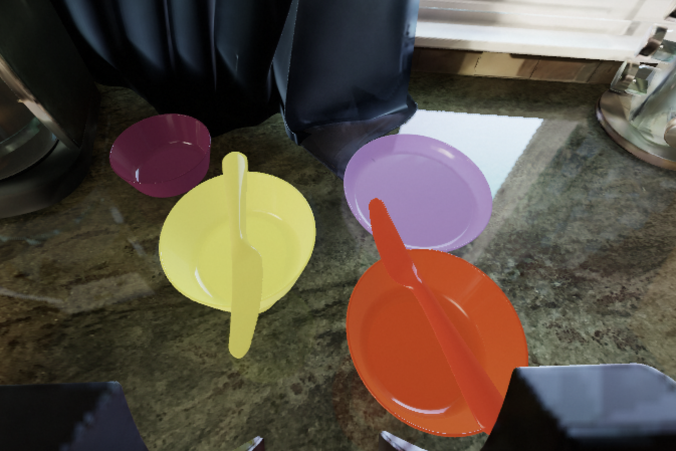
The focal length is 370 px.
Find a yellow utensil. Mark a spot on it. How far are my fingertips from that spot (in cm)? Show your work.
Where the fingertips would meet: at (321, 445), depth ~ 13.6 cm
Yellow utensil: at (253, 269), depth ~ 26.7 cm
Ahead = object depth - fingertip depth = 26.7 - 13.6 = 13.1 cm
Right of the fingertips ~ -5.3 cm
Down from the fingertips ~ -3.2 cm
Total distance = sqrt(ahead**2 + right**2 + down**2) = sqrt(13.1**2 + (-5.3)**2 + (-3.2)**2) = 14.5 cm
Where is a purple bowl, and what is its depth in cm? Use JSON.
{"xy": [161, 155], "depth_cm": 51.0}
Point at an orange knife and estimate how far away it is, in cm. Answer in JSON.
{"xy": [483, 405], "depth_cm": 21.4}
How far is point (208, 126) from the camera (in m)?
0.529
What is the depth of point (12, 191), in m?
0.433
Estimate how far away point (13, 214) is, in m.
0.442
